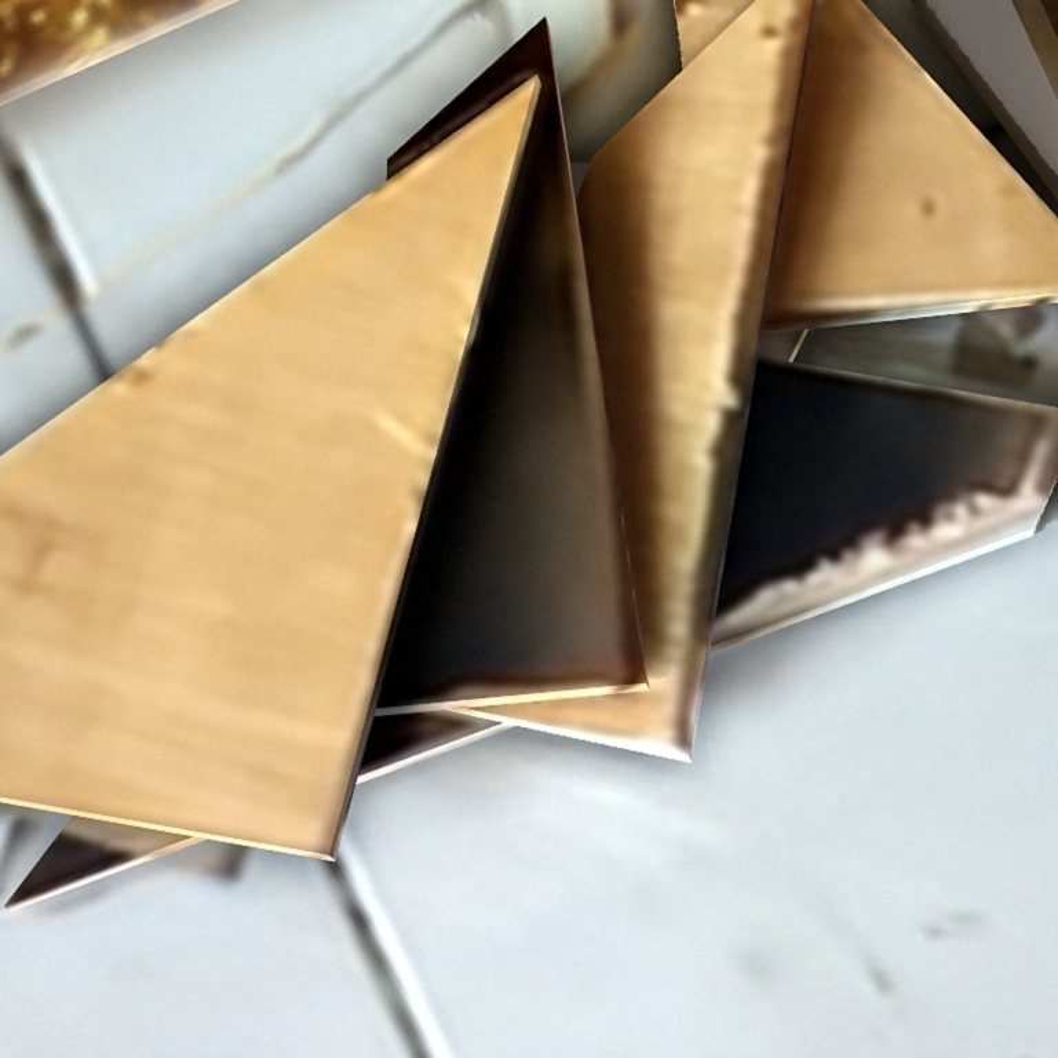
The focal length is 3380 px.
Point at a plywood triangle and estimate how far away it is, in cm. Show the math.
Location: (237, 664)
Edges: (91, 391), (435, 482)
Span in pixels = √((435 - 91)² + (482 - 391)²) = 356 px
Physical span ≈ 5.8 cm
Depth = focal length × physical span / span in pixels = 3380 × 5.8 / 356 = 55.1 cm
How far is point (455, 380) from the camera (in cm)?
52.1
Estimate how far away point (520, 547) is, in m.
0.514
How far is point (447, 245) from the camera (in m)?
0.528
